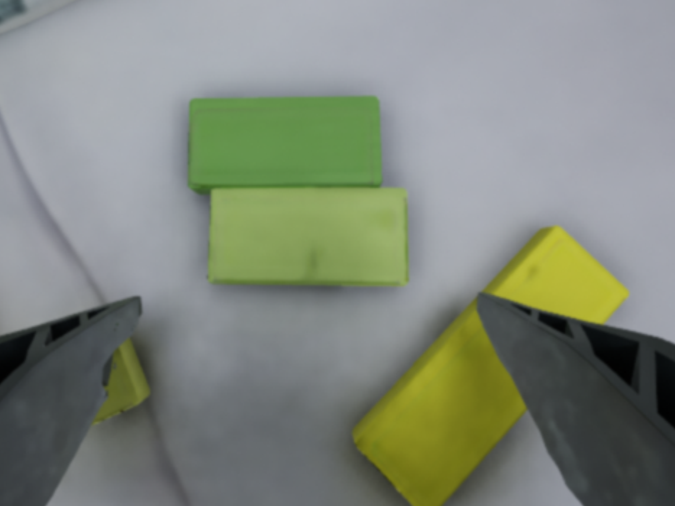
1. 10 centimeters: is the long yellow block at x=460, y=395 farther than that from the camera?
yes
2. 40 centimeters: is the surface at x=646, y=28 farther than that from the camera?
no
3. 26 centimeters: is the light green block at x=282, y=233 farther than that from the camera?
no
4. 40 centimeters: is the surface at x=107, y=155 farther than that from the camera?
no
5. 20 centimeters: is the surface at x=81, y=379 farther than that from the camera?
no
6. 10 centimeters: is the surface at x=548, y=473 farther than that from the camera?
yes
